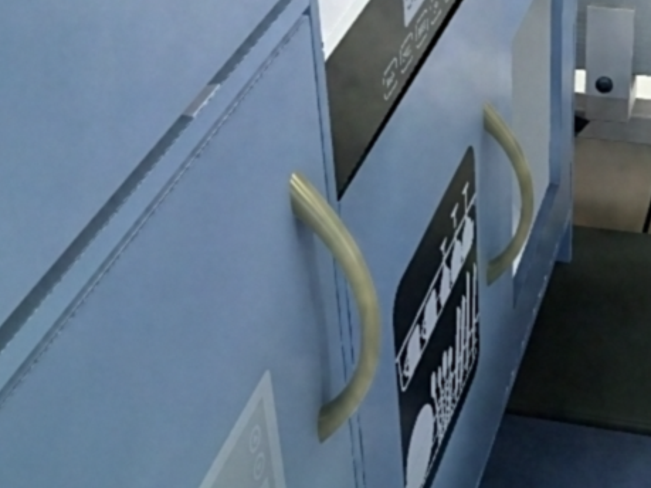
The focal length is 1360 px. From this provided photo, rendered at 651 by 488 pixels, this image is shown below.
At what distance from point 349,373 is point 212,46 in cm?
20.9

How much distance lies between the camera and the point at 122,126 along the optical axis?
0.356 metres

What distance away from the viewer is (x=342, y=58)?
1.687 feet

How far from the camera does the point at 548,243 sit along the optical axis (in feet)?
3.369

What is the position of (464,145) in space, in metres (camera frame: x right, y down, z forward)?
(0.073, -0.052, 0.714)

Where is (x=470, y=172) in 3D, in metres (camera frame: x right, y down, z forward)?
(0.079, -0.039, 0.733)

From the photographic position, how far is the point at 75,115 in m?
0.333

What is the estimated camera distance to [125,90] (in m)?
0.355

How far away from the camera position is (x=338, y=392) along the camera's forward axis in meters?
0.560

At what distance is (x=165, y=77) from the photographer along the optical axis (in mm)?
376

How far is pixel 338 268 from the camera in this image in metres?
0.540

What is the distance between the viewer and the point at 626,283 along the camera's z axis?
1.118 m

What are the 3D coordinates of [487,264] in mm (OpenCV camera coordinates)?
(97, 12, 807)
